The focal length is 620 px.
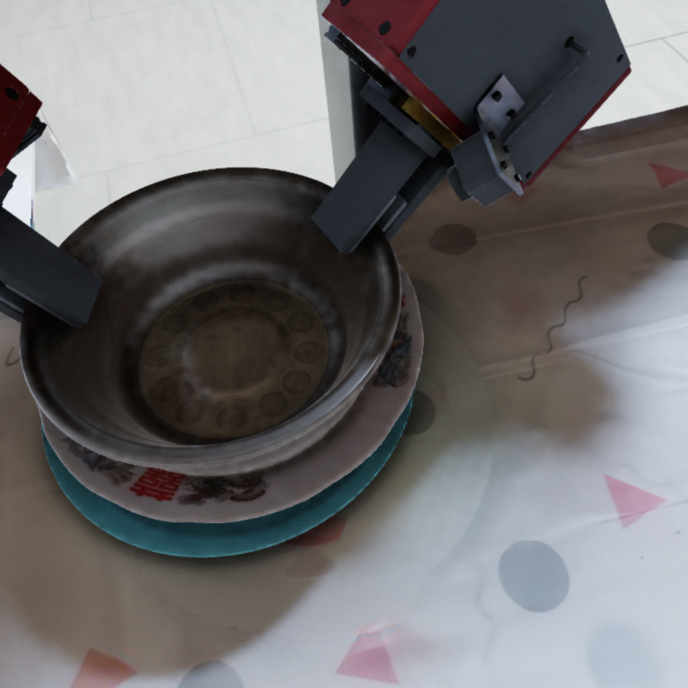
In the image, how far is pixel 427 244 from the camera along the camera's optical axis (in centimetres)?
40.3

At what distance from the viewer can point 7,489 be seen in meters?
0.326

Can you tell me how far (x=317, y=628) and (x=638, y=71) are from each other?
6.083 ft

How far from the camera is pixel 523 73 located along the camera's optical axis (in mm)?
275

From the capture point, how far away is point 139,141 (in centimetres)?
166.6

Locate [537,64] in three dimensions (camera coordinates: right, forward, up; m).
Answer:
(0.086, 0.276, 0.125)

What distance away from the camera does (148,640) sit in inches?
10.99

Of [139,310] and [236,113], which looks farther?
[236,113]

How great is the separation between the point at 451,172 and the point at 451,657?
0.214 metres

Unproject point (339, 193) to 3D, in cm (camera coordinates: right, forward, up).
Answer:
(-0.2, 30.8, 7.5)

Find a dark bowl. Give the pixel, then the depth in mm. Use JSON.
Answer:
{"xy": [270, 329], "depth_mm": 340}

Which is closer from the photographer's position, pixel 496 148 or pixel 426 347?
pixel 496 148

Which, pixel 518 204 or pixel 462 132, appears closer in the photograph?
pixel 462 132

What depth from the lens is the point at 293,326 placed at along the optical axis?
0.342 meters

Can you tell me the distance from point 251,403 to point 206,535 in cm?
6.8

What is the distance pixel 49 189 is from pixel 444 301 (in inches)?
59.16

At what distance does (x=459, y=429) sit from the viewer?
328mm

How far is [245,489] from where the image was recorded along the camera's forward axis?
11.10 inches
